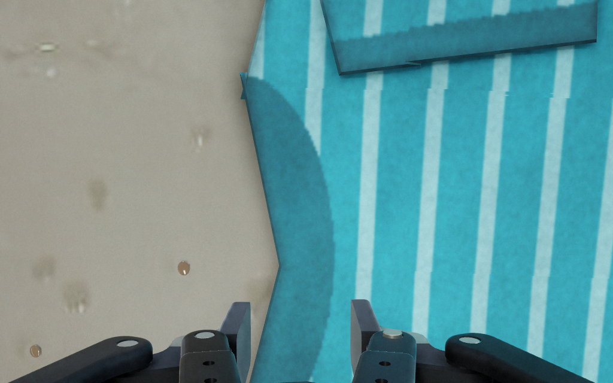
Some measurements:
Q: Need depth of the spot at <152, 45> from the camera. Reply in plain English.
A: Its depth is about 9.6 in.
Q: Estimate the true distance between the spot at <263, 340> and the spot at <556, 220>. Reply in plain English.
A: It's about 5.5 in.
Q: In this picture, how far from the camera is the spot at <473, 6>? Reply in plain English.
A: 9.0 in, roughly.
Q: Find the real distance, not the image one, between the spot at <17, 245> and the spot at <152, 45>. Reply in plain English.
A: That's roughly 4.3 in.
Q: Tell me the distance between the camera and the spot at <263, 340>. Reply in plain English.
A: It's about 10.0 in away.
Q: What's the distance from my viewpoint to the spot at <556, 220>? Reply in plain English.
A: The spot at <556, 220> sits about 9.6 in away.
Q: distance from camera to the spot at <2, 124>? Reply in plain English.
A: The spot at <2, 124> sits about 9.8 in away.
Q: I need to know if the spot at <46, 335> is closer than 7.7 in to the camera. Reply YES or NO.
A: NO
